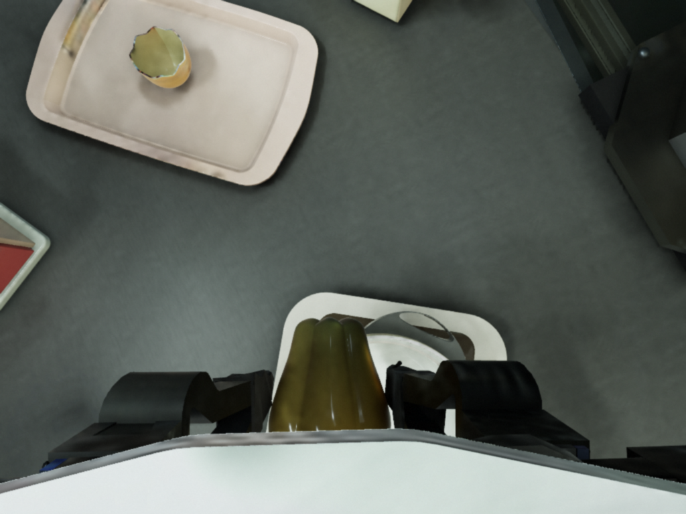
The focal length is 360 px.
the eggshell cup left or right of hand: left
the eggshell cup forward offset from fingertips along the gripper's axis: 13 centimetres
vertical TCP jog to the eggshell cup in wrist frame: 24 centimetres up
